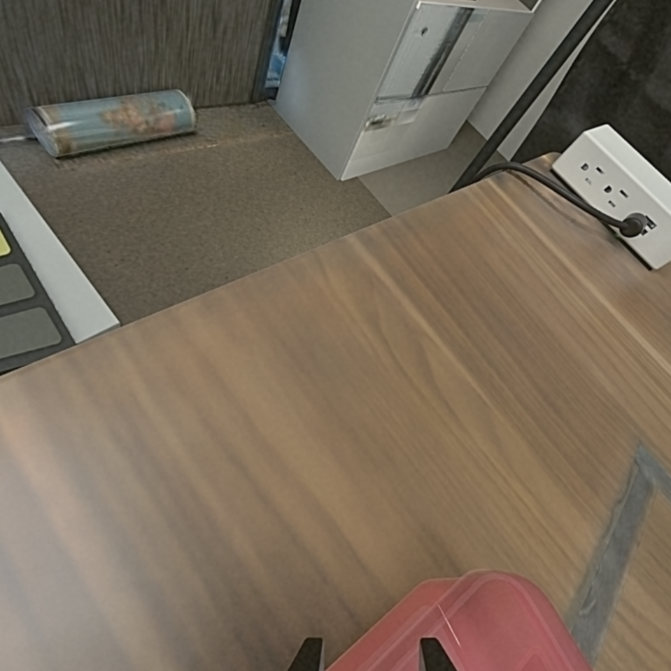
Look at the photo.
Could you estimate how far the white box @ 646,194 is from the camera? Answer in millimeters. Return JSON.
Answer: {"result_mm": 332}
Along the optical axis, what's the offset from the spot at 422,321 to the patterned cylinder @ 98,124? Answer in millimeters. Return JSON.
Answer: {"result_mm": 984}
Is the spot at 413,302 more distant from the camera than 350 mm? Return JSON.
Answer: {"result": false}
